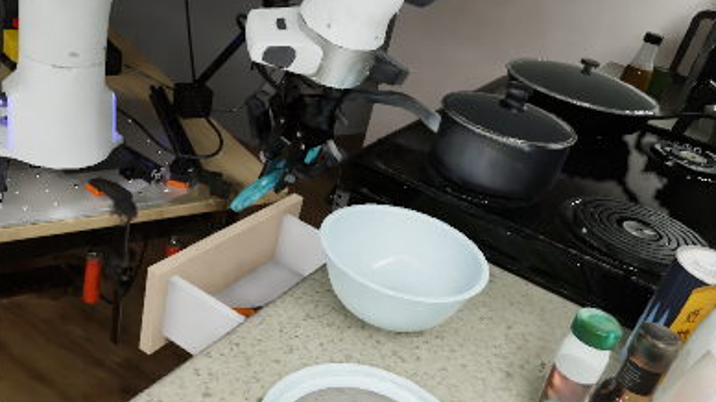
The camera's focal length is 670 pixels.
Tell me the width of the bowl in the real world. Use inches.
6.8
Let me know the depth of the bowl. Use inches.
31.5
